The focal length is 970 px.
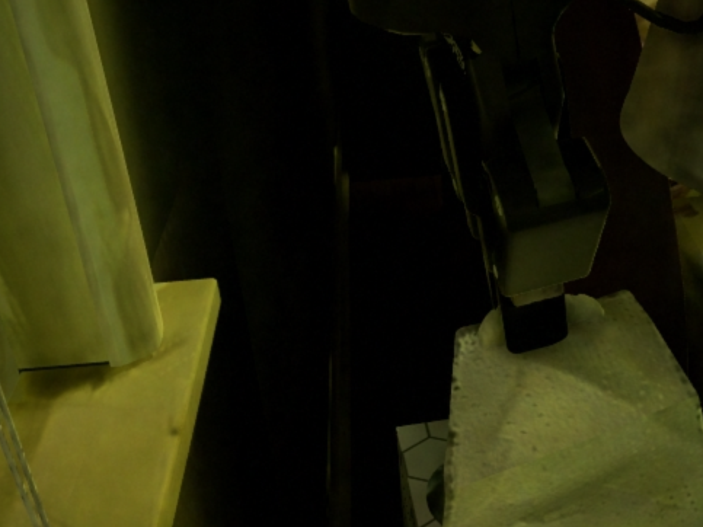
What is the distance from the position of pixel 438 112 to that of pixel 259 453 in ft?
1.911

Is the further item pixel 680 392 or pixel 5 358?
pixel 5 358

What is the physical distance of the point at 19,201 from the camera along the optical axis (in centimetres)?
39.2

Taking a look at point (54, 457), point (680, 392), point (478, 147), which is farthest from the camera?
point (54, 457)

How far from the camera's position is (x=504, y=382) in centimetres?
33.1

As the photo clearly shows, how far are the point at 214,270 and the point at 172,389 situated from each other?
301 millimetres

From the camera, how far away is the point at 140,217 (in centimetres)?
50.9

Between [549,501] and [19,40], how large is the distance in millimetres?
250

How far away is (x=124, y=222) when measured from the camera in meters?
0.402

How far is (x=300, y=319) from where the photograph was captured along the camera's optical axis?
1.289m

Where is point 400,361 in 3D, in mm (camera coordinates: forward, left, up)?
(1890, -97, -192)

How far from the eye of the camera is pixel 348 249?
2.292 metres

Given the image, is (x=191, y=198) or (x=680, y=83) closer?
(x=680, y=83)

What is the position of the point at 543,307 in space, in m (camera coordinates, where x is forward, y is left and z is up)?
(0.326, -0.065, -0.015)

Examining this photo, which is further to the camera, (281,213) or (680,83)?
(281,213)

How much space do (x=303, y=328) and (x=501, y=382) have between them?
0.994 metres

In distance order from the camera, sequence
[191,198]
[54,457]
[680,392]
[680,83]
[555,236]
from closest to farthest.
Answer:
[555,236] < [680,392] < [54,457] < [680,83] < [191,198]

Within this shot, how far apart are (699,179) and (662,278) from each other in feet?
1.019

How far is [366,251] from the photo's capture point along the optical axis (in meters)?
2.308

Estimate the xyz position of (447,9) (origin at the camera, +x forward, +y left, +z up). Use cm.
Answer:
(24.3, -2.4, 6.3)

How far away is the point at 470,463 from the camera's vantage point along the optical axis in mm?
318

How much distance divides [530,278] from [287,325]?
864 millimetres

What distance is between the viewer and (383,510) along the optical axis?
153.3 cm
